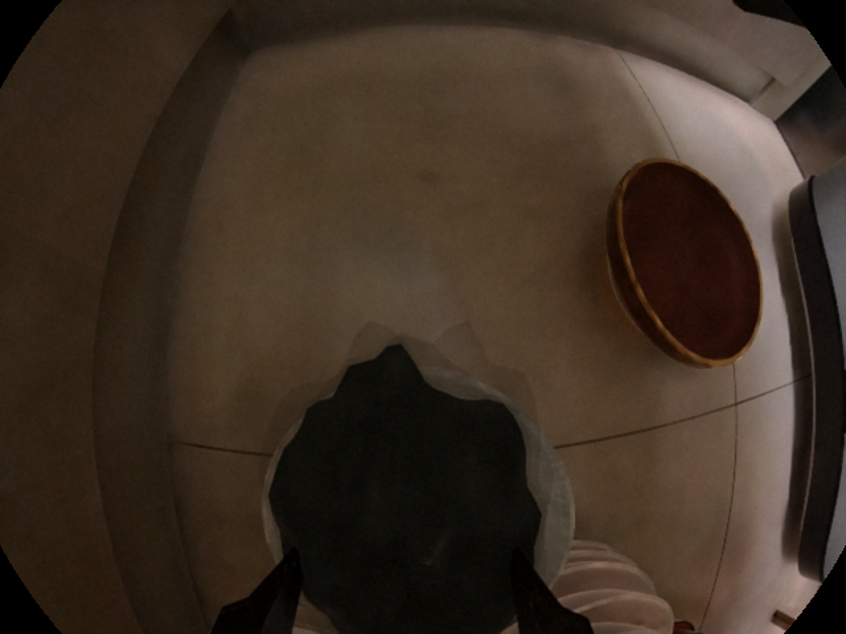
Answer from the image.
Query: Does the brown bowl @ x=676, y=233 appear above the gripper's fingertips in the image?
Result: Yes
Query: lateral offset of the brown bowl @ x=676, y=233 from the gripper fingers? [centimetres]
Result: 23.8 centimetres to the right
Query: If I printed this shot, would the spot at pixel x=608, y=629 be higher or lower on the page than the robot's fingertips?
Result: Lower
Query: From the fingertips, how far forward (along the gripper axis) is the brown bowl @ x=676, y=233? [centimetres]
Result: Roughly 18.2 centimetres
